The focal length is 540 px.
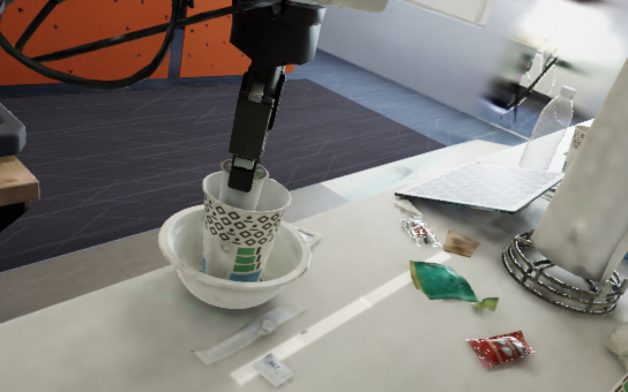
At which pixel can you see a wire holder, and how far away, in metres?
(623, 286), 0.707 metres

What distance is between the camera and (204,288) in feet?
1.718

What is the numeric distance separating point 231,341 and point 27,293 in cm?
147.0

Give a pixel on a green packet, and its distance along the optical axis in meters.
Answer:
(442, 276), 0.684 meters

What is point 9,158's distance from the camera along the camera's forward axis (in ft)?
2.479

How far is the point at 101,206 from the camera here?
2249 mm

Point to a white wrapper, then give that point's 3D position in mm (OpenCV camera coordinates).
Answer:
[247, 331], at (-65, 133, 529)

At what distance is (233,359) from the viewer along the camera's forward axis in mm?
497

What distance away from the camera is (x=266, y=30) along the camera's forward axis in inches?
16.90

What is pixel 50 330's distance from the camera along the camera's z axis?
0.479m

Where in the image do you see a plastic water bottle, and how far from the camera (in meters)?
(557, 127), 1.102 meters

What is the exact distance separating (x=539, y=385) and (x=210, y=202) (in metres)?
0.390

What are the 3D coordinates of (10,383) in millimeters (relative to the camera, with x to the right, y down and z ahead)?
(-236, 146, 423)

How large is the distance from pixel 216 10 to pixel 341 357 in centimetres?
34.1

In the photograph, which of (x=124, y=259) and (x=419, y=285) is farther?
(x=124, y=259)

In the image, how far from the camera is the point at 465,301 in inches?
26.40

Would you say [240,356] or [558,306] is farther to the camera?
[558,306]

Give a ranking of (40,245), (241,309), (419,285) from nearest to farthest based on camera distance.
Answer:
(241,309) < (419,285) < (40,245)

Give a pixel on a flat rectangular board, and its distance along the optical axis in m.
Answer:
(498, 193), 0.880 m

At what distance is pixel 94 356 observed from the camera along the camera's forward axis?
464 mm

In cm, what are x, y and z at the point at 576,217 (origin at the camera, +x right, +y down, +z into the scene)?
(34.0, 2.8, 69.3)

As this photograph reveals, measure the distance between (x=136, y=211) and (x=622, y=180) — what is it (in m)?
1.977
